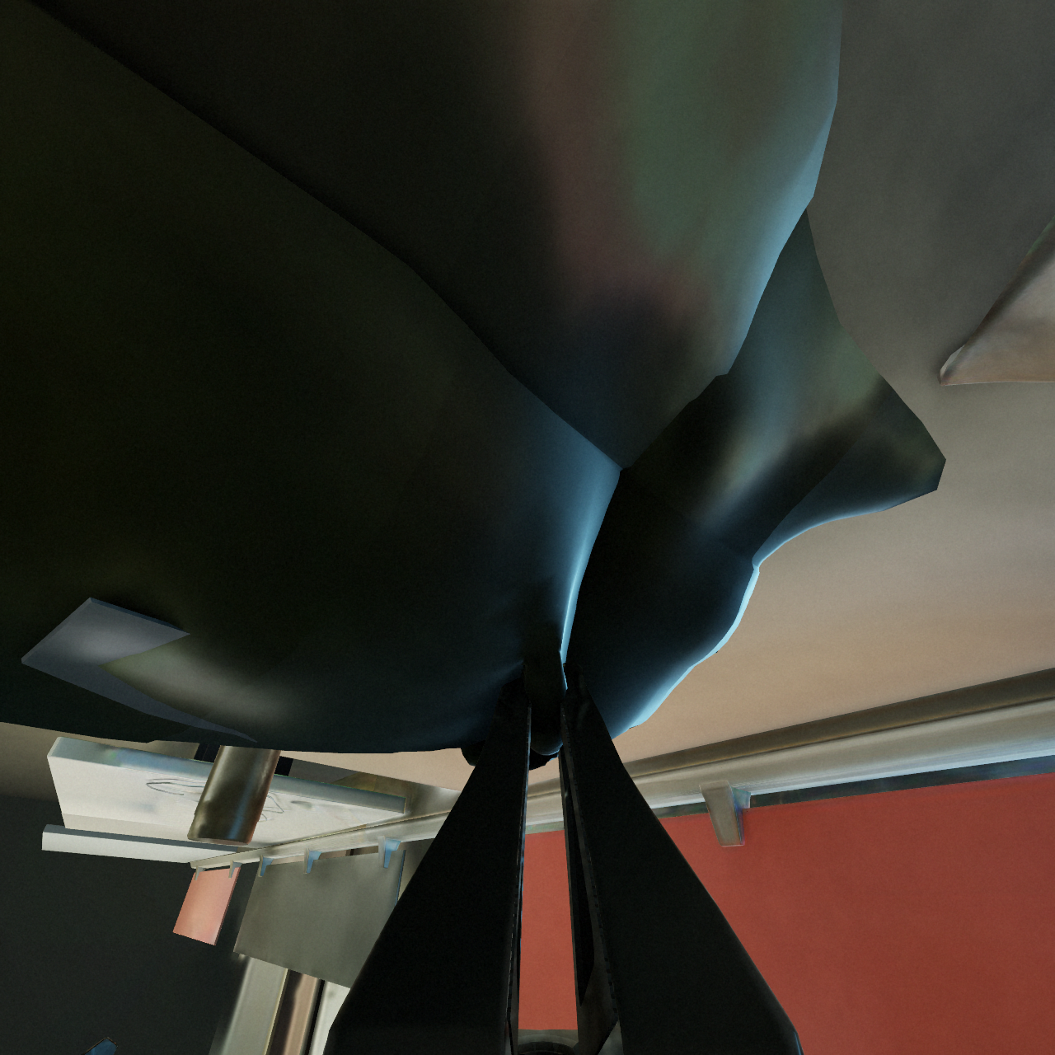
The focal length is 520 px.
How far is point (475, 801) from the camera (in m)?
0.084
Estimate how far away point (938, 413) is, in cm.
26.6
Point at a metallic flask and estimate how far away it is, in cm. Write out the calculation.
Location: (229, 822)
Endpoints: (205, 785), (264, 804)
Size in the image = √((264 - 205)² + (804 - 785)²) = 62 px
Actual size ≈ 7.3 cm
Distance from the camera = focal length × actual size / size in the image = 520 × 7.3 / 62 = 61.2 cm
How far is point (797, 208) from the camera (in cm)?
12.0
